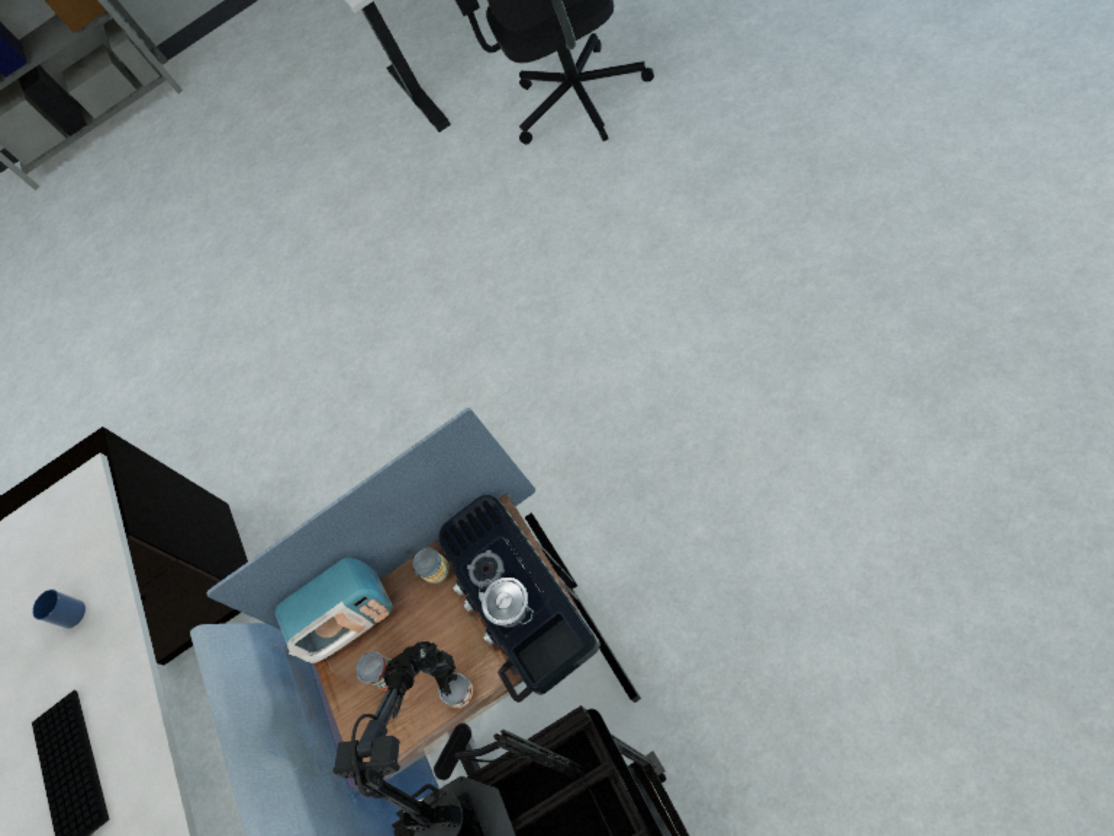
- the teal toy microwave broader than 0.49 meters
Reply YES or NO.
- NO
- What's the silver cookware located at [512, 600]'s width?
- Somewhere near 0.10 meters.
- Tell me: the dark toy stove located at [477, 539] or the blue mug, which is nearer the camera?
- The closer one is the dark toy stove.
